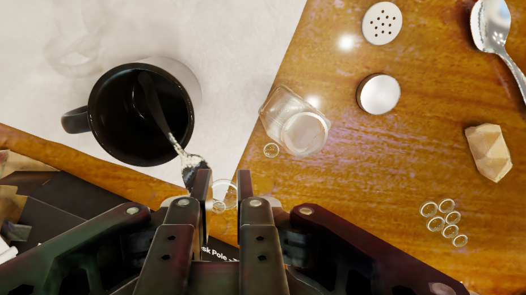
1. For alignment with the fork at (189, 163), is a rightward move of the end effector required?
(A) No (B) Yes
(A) No
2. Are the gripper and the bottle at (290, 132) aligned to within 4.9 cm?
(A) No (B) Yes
(A) No
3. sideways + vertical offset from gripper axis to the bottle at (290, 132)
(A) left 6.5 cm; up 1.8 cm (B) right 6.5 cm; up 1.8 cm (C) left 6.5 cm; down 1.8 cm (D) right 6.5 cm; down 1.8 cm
(D) right 6.5 cm; down 1.8 cm
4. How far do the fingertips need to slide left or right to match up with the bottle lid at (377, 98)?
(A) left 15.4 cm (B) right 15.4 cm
(B) right 15.4 cm
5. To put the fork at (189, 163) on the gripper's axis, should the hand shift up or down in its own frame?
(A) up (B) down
(B) down
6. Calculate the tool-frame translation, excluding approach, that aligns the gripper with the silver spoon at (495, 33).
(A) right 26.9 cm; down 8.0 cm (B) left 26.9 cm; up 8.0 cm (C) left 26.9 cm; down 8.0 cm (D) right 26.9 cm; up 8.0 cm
(D) right 26.9 cm; up 8.0 cm
